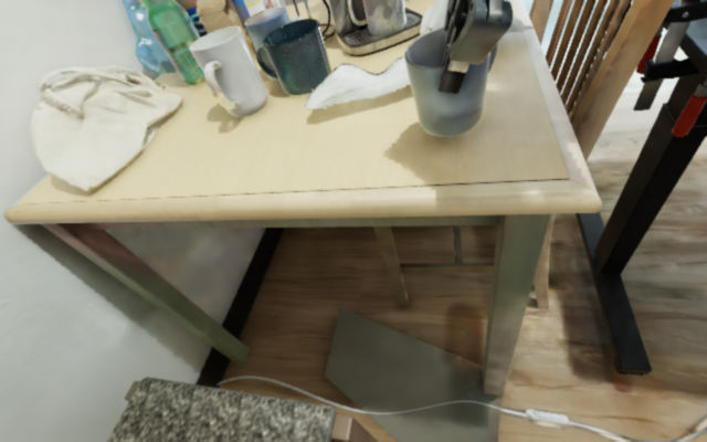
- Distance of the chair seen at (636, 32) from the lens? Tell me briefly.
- Maybe 0.450 metres.
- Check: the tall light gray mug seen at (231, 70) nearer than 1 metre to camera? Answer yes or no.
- yes
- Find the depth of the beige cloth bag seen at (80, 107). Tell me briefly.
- 0.586 metres.
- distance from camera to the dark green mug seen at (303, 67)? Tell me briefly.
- It's about 0.580 metres away.
